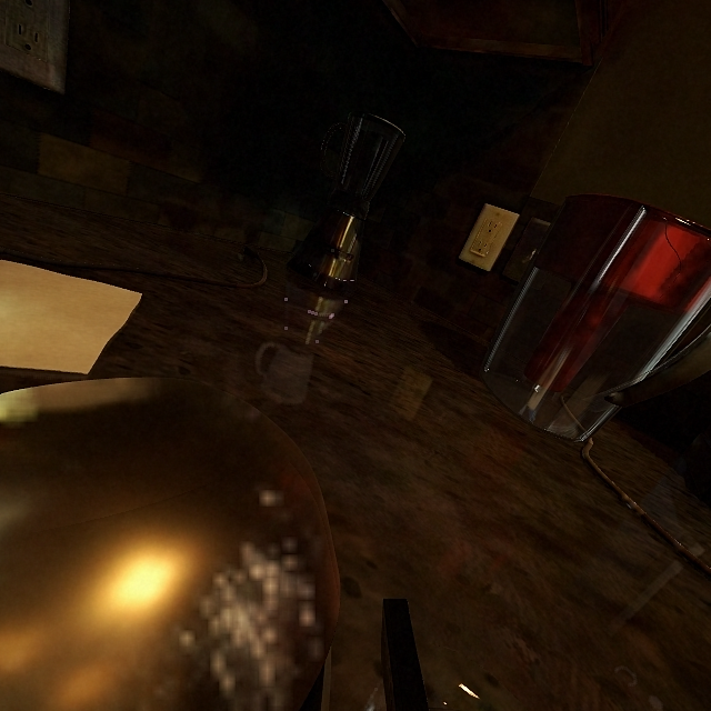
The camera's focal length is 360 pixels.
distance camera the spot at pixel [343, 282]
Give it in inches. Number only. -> 26.3
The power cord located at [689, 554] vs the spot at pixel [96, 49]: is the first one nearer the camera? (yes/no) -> Yes
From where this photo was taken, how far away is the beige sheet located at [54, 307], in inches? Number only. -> 10.2
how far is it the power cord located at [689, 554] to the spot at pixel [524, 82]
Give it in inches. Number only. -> 30.8
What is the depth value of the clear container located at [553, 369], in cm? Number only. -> 37.7
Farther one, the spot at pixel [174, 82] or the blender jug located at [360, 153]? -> blender jug located at [360, 153]
